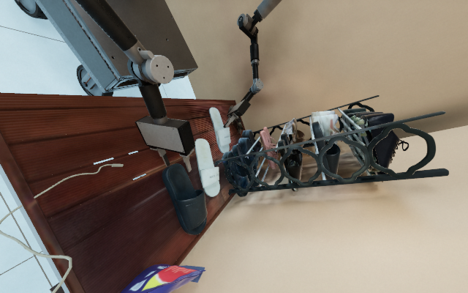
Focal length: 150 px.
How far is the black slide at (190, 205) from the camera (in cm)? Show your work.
Actual size ≈ 27.8 cm
Opposite edges: (174, 163), (201, 232)
Size in pixels = √((201 − 174)² + (232 − 163)²) = 74 px
Distance from the camera = focal length × actual size / size in pixels = 150 × 27.8 / 74 = 56.4 cm
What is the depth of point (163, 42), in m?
0.714
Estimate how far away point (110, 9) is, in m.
0.235
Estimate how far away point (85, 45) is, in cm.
49.1
